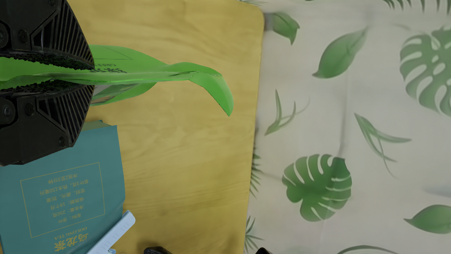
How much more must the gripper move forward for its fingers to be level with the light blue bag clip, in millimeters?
About 240 mm.
